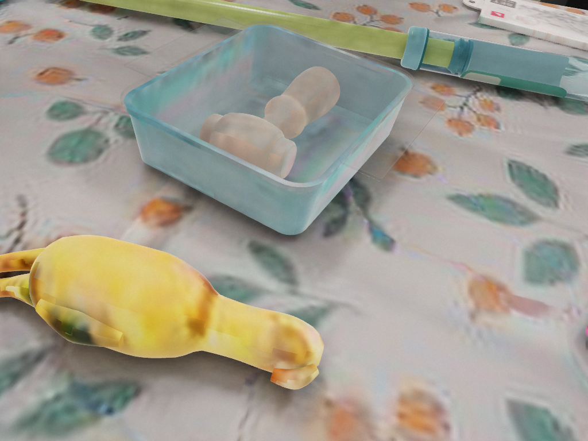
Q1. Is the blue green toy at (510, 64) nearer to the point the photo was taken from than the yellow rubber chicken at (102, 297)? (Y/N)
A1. N

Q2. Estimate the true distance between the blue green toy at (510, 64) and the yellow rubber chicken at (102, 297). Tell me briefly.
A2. ~33.4 centimetres

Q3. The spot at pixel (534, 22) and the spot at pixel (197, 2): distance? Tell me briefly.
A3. Just about 31.9 centimetres.

